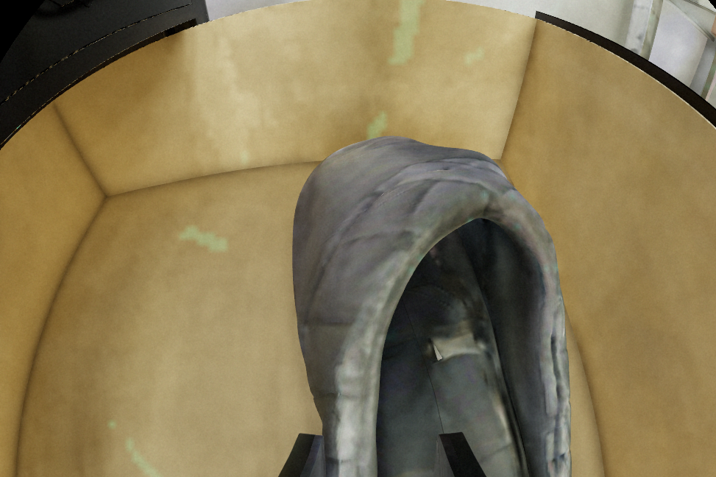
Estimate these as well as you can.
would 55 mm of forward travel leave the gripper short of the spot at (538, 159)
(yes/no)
yes
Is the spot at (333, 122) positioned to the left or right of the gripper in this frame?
left
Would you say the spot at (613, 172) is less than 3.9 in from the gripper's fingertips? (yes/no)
no
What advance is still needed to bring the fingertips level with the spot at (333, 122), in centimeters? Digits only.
13.4
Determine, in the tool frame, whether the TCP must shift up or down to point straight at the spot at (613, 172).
up
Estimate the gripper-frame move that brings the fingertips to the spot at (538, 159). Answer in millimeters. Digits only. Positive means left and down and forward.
-113, -138, 105
